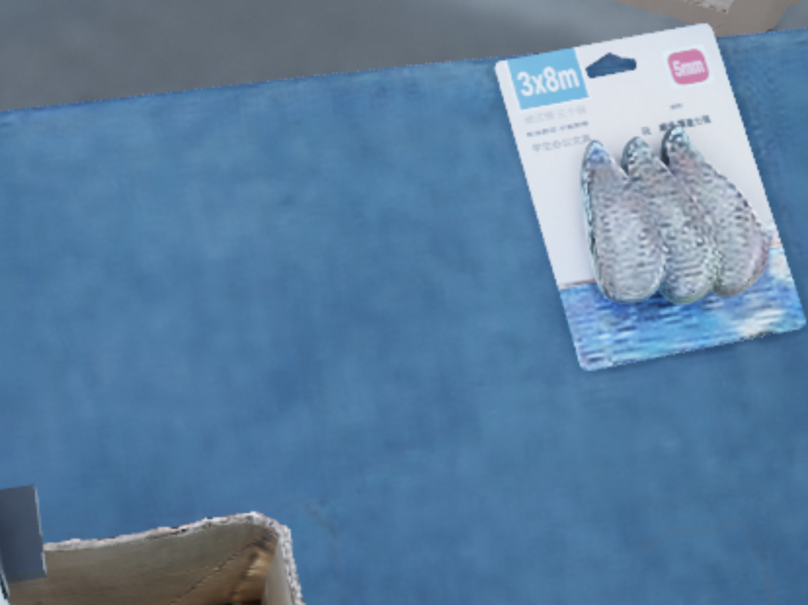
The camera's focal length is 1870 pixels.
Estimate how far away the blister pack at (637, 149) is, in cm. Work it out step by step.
Actual span ≈ 17.1 cm
Edge pixels: (606, 41), (694, 348)
Span in the image = √((694 − 606)² + (348 − 41)²) = 319 px
Distance from the camera = focal length × actual span ÷ span in the image = 1870 × 17.1 ÷ 319 = 100.2 cm
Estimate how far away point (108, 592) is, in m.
0.78
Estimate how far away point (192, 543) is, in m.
0.73
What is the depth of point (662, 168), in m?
0.95
